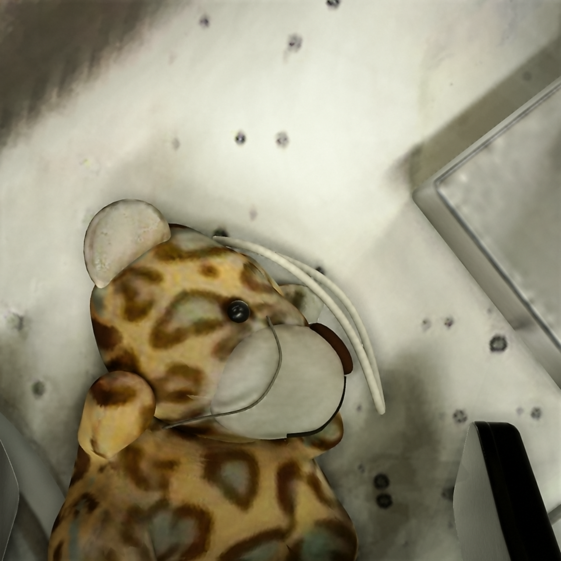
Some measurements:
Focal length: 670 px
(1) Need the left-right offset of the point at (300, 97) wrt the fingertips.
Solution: right: 1.1 centimetres
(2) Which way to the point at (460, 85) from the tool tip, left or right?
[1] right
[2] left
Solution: 1
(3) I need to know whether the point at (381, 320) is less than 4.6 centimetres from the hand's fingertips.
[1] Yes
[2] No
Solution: 1
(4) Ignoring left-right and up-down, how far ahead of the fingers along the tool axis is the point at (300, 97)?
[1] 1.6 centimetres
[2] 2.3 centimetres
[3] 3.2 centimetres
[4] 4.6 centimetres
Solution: 4
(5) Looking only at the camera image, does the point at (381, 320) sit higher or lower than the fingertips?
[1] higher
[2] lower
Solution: 1
